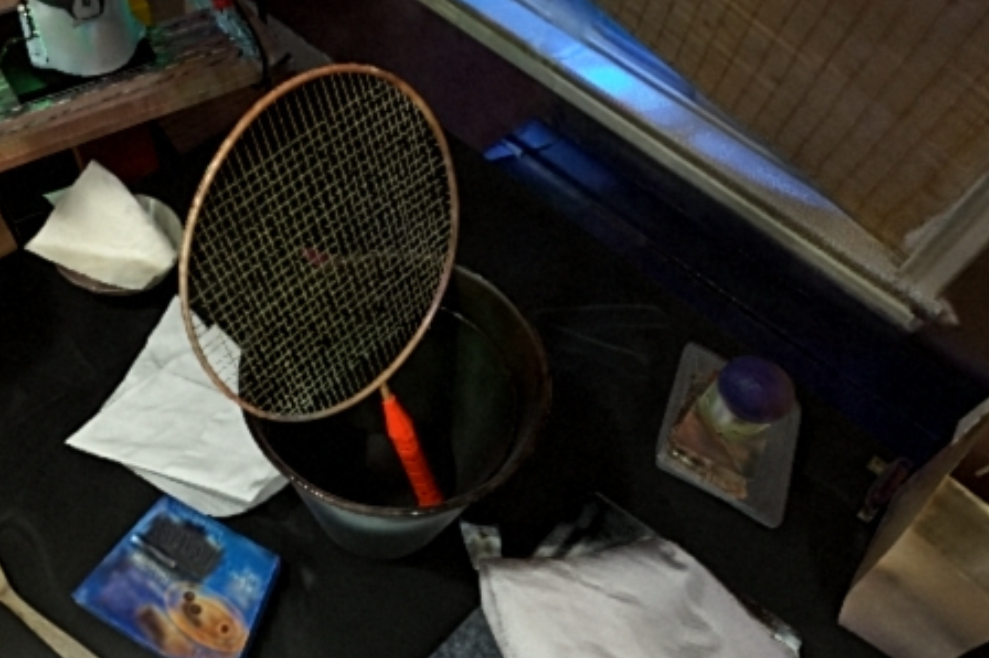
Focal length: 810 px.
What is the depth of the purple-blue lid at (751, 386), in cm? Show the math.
Real size ≈ 8.3 cm
Edges: (728, 363), (782, 417)
Size in pixels = sqrt((782 - 728)^2 + (417 - 363)^2) = 76 px
Depth = focal length * real size / size in pixels = 810 * 8.3 / 76 = 88.5 cm
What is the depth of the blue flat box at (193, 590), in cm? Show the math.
Real size ≈ 18.0 cm
Edges: (120, 543), (255, 630)
Size in pixels = sqrt((255 - 120)^2 + (630 - 543)^2) = 161 px
Depth = focal length * real size / size in pixels = 810 * 18.0 / 161 = 90.6 cm
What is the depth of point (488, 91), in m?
1.964
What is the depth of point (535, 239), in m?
1.183
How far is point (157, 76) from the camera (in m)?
1.288
